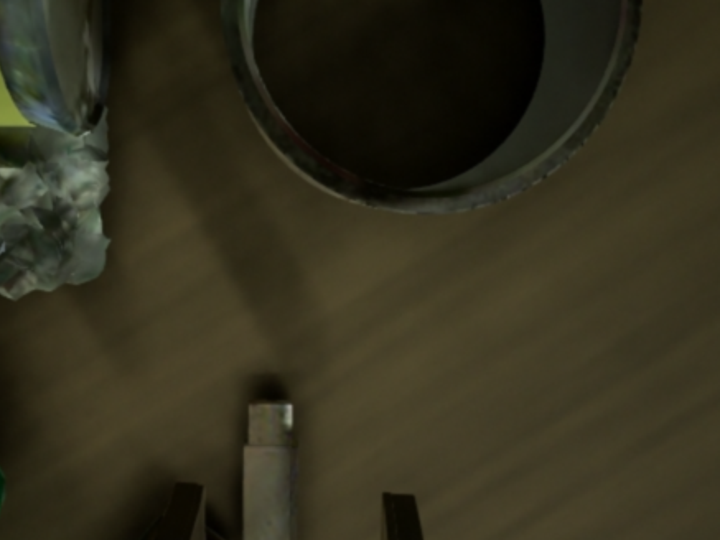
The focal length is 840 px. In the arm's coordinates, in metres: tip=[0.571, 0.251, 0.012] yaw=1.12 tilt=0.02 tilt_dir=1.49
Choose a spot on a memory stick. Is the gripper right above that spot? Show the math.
Memory stick: pixel (266, 537)
Where the gripper would land: (291, 477)
Error right in the image ≈ -0.007 m
Error up in the image ≈ -0.018 m
Image right, in the arm's axes = (cos(yaw), sin(yaw)) = (cos(1.12), sin(1.12)) = (0.436, 0.900)
Image up, in the arm's axes = (-sin(yaw), cos(yaw)) = (-0.900, 0.436)
Move = error right × image right + error up × image up = -0.007 × (0.436, 0.900) + (-0.018) × (-0.900, 0.436) = (0.013, -0.014) m
Target = tip + move = (0.571, 0.251) + (0.013, -0.014) = (0.584, 0.237) m
Distance to move = √(0.013² + (-0.014)²) = 0.019 m
Lined up (within 0.02 m)? 0.019 < 0.02, so yes
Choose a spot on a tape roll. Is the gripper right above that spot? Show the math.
Tape roll: pixel (574, 51)
Where the gripper would land: (291, 477)
Error right in the image ≈ 0.065 m
Error up in the image ≈ 0.109 m
Image right, in the arm's axes = (cos(yaw), sin(yaw)) = (cos(1.12), sin(1.12)) = (0.436, 0.900)
Image up, in the arm's axes = (-sin(yaw), cos(yaw)) = (-0.900, 0.436)
Move = error right × image right + error up × image up = 0.065 × (0.436, 0.900) + 0.109 × (-0.900, 0.436) = (-0.070, 0.106) m
Target = tip + move = (0.571, 0.251) + (-0.070, 0.106) = (0.501, 0.357) m
Distance to move = √((-0.070)² + 0.106²) = 0.127 m
Lined up (within 0.02 m)? 0.127 ≥ 0.02, so no
